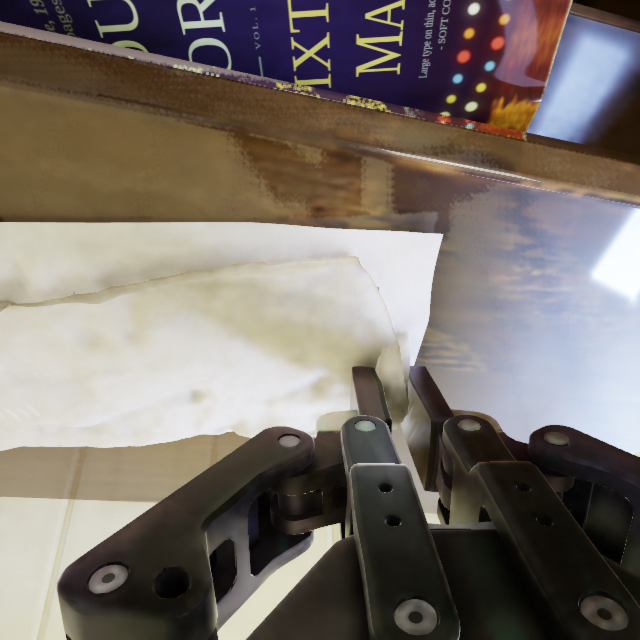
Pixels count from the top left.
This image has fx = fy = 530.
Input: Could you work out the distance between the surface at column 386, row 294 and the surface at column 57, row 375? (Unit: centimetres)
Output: Around 10.7 cm
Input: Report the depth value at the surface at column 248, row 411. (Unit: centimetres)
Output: Around 19.2 cm
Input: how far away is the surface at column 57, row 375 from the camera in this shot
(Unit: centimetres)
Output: Around 16.9 cm
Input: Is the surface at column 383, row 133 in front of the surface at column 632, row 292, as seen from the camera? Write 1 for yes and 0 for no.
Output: 1
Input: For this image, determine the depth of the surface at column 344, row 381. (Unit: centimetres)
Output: Around 17.5 cm
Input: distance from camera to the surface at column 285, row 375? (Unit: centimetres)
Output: Around 17.6 cm
